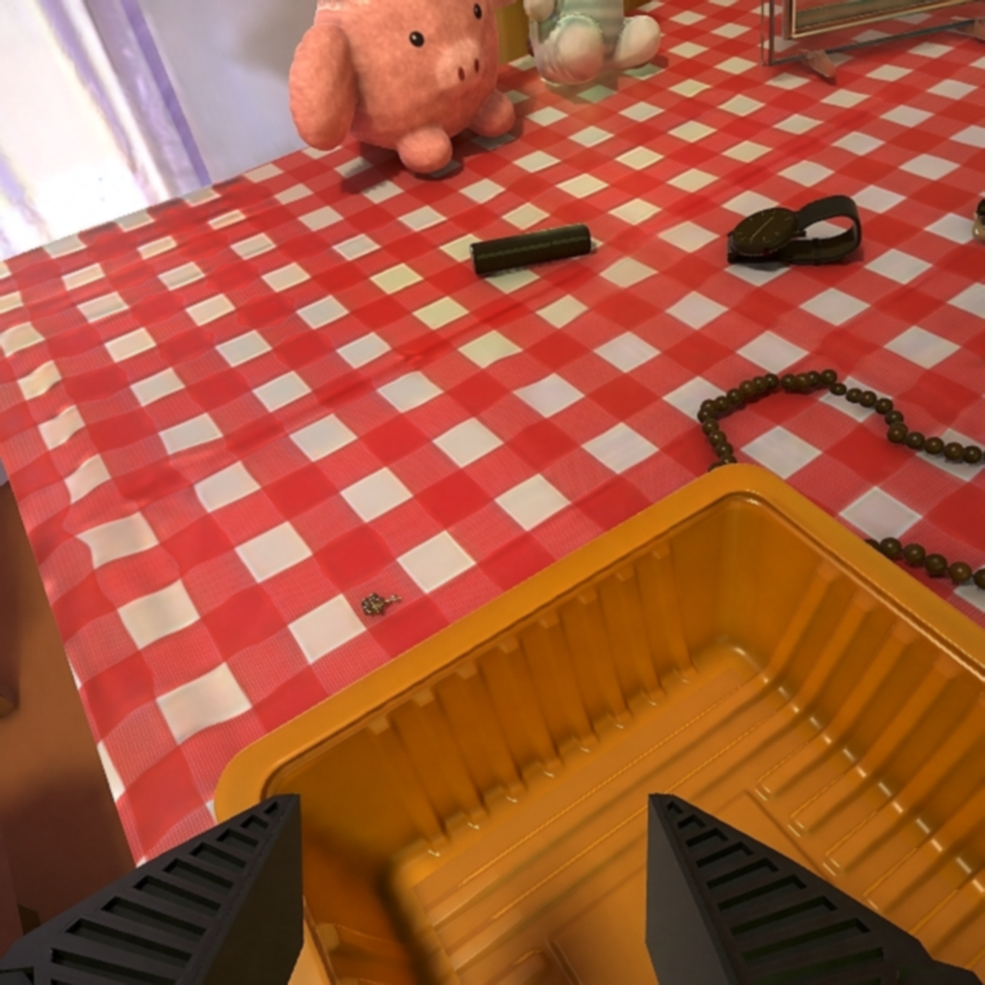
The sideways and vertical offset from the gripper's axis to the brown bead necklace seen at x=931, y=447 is 19 cm right and 7 cm up.
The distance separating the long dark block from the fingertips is 40 cm.
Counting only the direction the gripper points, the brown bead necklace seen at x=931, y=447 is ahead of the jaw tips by 20 cm.
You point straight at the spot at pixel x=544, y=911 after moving 2 cm right and 7 cm down.
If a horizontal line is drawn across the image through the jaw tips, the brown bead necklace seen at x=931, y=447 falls above it.
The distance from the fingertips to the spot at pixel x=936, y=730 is 16 cm.
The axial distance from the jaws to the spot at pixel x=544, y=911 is 9 cm.
